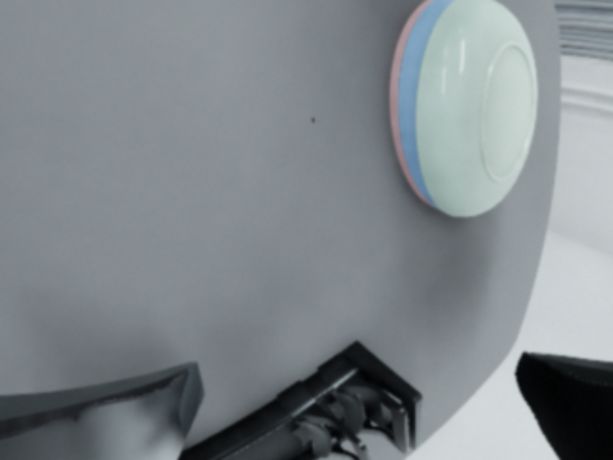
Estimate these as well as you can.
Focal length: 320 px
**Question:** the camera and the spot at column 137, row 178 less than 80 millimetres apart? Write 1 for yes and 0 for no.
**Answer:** 0

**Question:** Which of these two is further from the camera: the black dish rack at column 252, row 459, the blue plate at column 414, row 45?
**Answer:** the black dish rack

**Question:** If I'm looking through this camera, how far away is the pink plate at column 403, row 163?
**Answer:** 217 millimetres

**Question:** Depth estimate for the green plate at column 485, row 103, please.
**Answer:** 178 millimetres

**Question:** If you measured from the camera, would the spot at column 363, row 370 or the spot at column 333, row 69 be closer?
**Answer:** the spot at column 333, row 69

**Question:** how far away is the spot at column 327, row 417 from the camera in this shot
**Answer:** 209 millimetres

